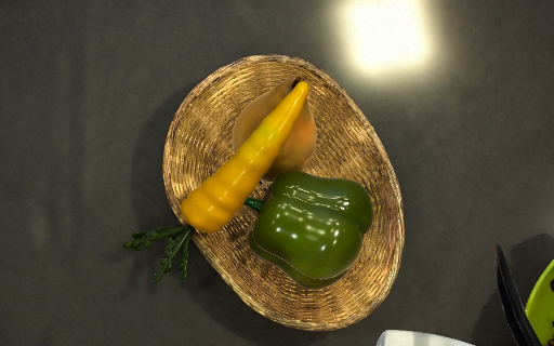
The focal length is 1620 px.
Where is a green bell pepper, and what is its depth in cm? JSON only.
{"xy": [307, 236], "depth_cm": 122.1}
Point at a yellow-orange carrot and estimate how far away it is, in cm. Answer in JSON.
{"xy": [240, 170], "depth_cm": 121.4}
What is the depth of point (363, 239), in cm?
129.6
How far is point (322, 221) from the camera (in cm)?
122.1
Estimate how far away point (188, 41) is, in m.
1.337
